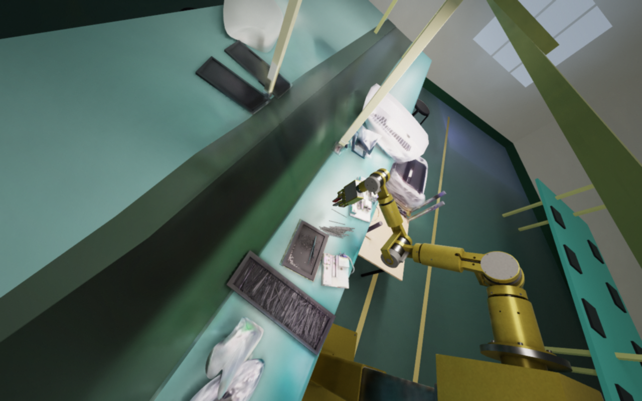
Tell me the actual length of the small dark grey tray at (x=303, y=271). Use centimetres. Digits only. 25.7
Along its longest axis, how long is the long dark grey tray at (x=251, y=253) in centimetres? Digits only. 48.2
Can you tell me whether the small dark grey tray at (x=303, y=271) or the bag at (x=252, y=333) is closer to the camera? bag
The small dark grey tray at (x=303, y=271): how wide in centimetres? Digits only. 18.2
Which sits in front relative to the camera, the pale yellow post at (x=440, y=20) or the white plastic bag at (x=405, y=140)? pale yellow post
What is the distance between the camera and the long dark grey tray at (x=251, y=253) in centimetres? Digits only. 92.3
